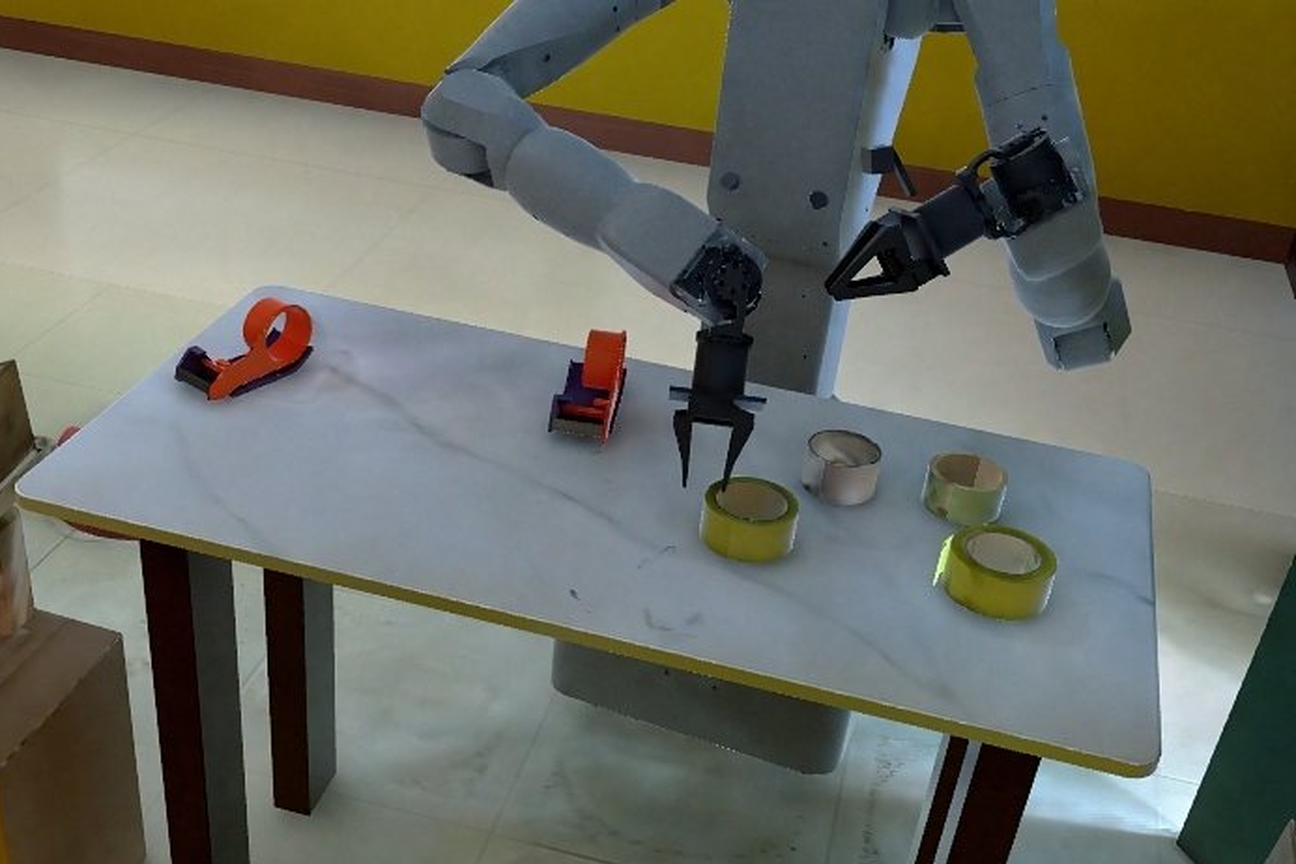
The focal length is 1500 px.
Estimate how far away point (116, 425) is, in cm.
173.1
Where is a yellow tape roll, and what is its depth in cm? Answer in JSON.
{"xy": [765, 532], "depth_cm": 157.2}
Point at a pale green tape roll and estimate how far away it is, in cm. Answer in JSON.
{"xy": [975, 479], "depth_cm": 174.9}
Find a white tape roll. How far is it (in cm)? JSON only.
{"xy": [827, 475], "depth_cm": 169.6}
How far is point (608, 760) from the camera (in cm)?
244.5
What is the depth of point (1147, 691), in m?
1.462
